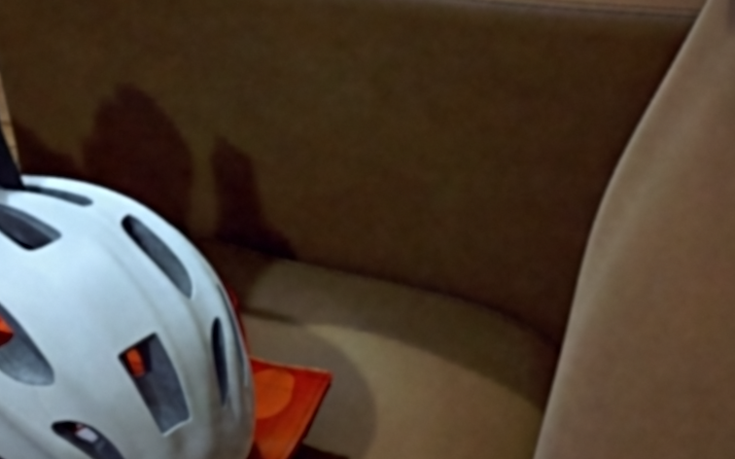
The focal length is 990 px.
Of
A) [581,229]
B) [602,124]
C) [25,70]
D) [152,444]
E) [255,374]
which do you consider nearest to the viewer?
[152,444]

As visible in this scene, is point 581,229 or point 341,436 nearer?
point 341,436

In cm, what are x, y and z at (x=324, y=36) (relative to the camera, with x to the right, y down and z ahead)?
(-3.2, -14.1, 72.1)

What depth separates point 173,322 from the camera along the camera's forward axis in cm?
50.4

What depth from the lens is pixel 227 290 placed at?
0.776 m

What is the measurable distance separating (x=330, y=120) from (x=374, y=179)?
60 mm

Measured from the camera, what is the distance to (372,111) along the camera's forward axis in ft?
2.445

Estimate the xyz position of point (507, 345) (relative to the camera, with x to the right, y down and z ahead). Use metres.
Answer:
(0.109, 0.090, 0.774)

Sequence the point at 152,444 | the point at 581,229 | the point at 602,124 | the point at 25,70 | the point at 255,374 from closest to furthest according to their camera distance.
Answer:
the point at 152,444
the point at 255,374
the point at 602,124
the point at 581,229
the point at 25,70

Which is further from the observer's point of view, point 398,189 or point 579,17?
point 398,189

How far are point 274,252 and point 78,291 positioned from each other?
382mm

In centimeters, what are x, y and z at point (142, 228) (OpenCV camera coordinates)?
(-12.5, -0.1, 54.8)

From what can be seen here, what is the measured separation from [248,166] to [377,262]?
0.439 ft

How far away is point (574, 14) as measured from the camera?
660 mm

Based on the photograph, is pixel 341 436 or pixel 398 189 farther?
pixel 398 189

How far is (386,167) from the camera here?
0.772 meters

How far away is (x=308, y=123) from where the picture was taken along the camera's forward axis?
769 mm

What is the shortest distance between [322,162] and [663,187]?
0.369 m

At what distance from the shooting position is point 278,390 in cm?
63.7

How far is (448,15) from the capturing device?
0.682 metres

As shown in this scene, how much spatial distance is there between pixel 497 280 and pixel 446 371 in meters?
0.109

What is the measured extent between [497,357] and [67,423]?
0.319 m

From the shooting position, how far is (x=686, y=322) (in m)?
0.347
